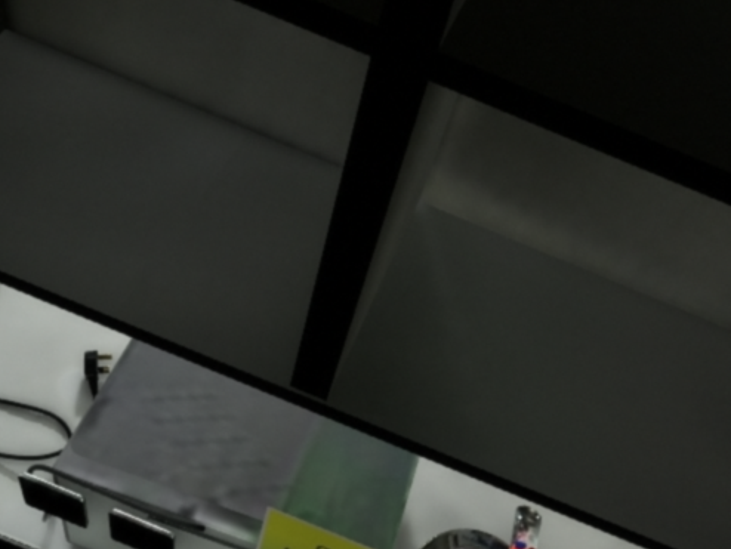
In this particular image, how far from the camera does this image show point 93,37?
85.6 centimetres

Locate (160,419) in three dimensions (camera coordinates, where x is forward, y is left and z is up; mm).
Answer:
(1104, 268, -191)

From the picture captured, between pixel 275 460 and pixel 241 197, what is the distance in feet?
1.415

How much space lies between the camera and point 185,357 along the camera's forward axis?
69.9cm

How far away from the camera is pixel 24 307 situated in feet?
4.823

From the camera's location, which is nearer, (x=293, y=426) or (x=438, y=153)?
(x=438, y=153)

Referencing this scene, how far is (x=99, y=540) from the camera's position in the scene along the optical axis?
3.857 ft

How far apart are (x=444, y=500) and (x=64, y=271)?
2.843 ft

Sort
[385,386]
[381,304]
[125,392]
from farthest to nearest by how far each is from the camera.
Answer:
[125,392]
[381,304]
[385,386]

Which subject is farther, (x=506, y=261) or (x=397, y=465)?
(x=397, y=465)

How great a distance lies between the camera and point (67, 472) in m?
1.036

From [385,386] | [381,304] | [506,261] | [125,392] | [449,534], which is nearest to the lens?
[385,386]

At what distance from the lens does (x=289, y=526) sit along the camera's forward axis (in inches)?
34.81

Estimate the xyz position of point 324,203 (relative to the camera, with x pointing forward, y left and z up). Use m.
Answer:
(0.824, 0.039, 0.069)

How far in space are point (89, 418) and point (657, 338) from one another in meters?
0.712

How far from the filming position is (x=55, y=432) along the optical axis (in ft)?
4.376

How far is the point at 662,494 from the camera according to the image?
2.255 feet

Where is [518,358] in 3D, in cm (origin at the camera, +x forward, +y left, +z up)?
(75.0, -13.9, -7.7)

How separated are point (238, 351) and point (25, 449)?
2.525ft

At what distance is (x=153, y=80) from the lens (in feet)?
2.853

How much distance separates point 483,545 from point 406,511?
139 millimetres

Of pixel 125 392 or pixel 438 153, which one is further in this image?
pixel 125 392

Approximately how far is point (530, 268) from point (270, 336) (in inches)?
10.89
